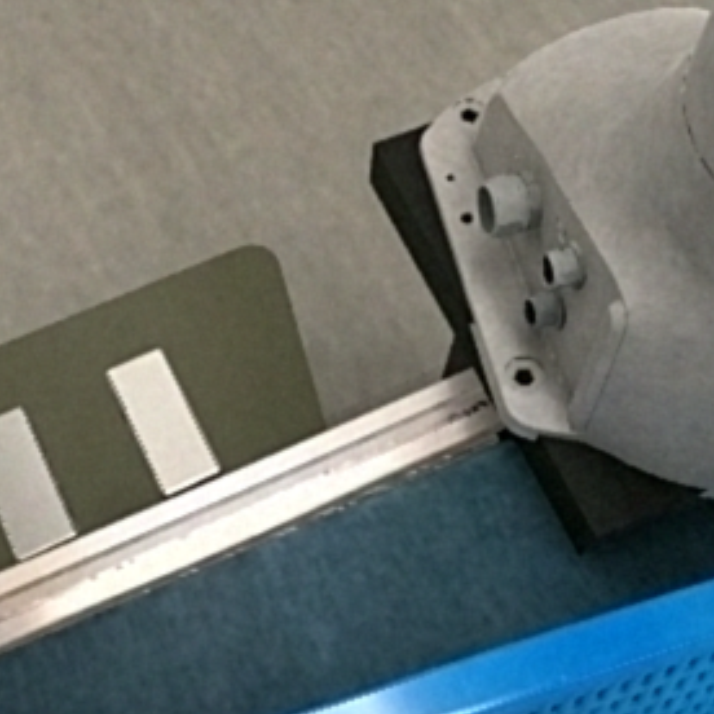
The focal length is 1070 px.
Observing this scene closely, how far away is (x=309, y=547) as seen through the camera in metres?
0.429

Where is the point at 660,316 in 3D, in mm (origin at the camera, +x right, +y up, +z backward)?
(100, 12, -362)

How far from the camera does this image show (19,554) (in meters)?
0.456

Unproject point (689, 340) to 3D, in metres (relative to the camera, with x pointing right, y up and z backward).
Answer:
(0.110, 0.004, -0.363)

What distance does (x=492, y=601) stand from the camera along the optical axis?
0.423 m

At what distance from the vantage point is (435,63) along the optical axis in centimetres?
153.1

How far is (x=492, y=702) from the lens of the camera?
301 millimetres

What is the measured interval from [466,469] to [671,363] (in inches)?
4.20

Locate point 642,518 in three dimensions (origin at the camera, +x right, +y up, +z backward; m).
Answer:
(0.110, -0.064, -0.418)

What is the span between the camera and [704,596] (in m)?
0.320

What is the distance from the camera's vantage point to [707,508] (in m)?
0.447

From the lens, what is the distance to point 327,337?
1.321 m

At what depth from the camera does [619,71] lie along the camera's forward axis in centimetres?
39.9
